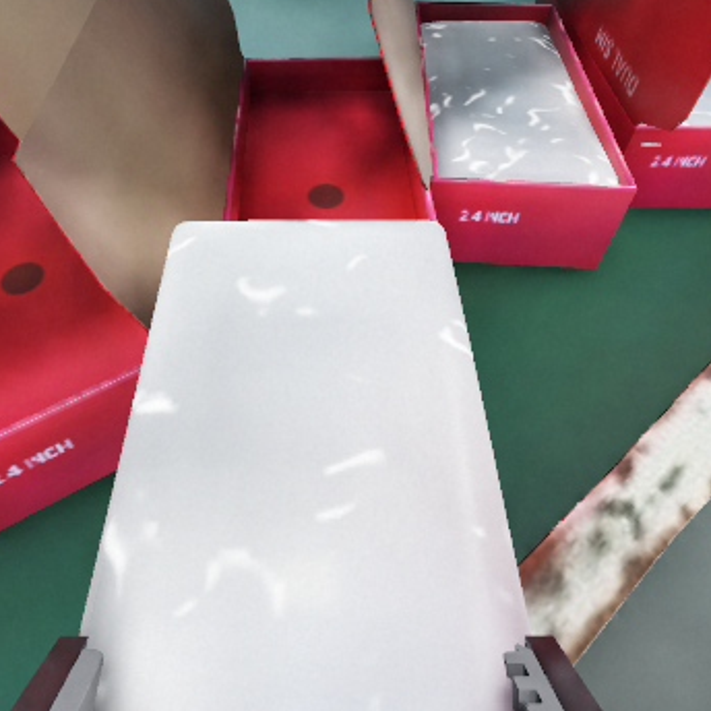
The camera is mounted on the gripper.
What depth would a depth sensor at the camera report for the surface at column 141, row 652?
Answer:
Roughly 0.08 m.
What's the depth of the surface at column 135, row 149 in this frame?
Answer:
Its depth is about 0.14 m.
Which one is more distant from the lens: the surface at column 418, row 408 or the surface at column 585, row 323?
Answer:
It's the surface at column 585, row 323.
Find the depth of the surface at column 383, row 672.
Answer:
Approximately 0.08 m.
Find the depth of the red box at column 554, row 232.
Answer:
0.22 m, roughly.
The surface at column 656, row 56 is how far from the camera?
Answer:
0.21 m from the camera.
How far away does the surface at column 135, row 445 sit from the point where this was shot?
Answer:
I'd say 0.10 m.
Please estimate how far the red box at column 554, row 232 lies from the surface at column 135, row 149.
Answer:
I get 0.15 m.
